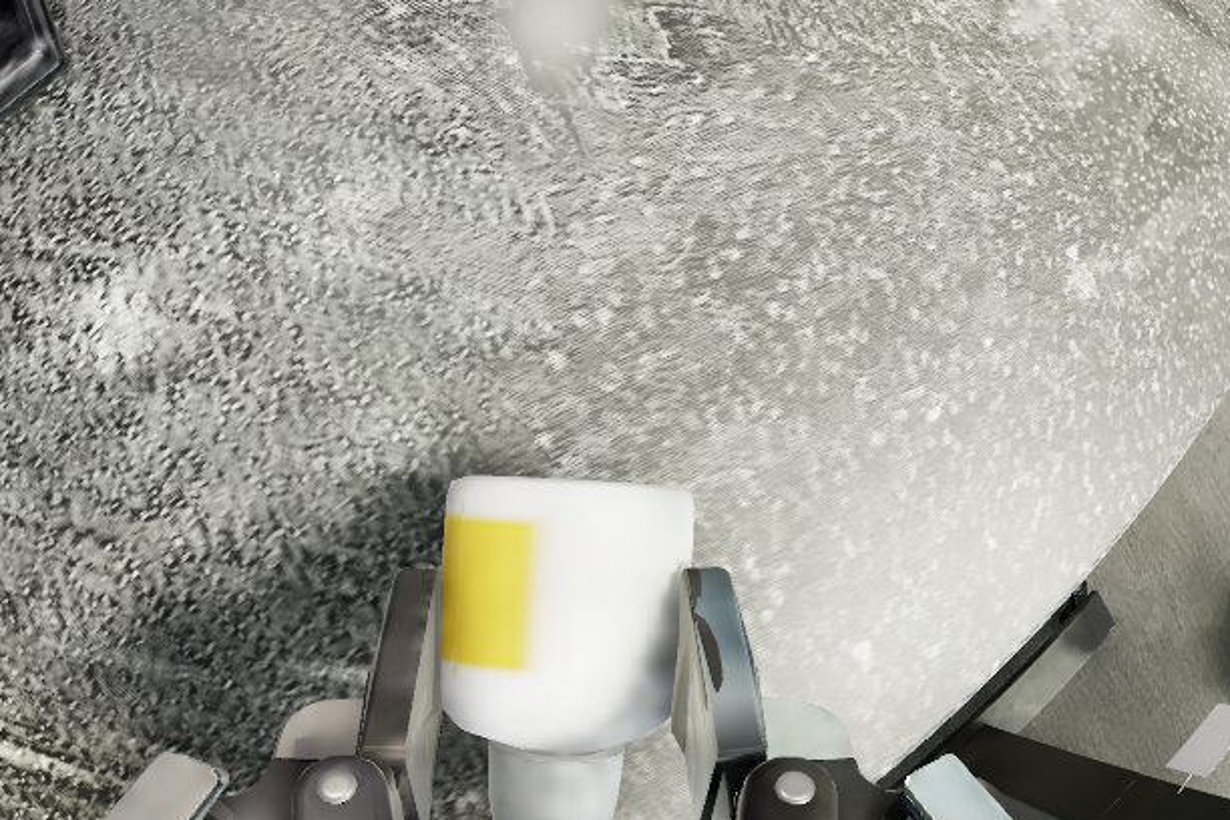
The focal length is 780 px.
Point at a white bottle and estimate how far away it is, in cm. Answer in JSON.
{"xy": [589, 634], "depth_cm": 11.3}
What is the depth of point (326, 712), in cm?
9.5
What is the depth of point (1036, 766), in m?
0.678
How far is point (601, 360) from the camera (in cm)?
17.8
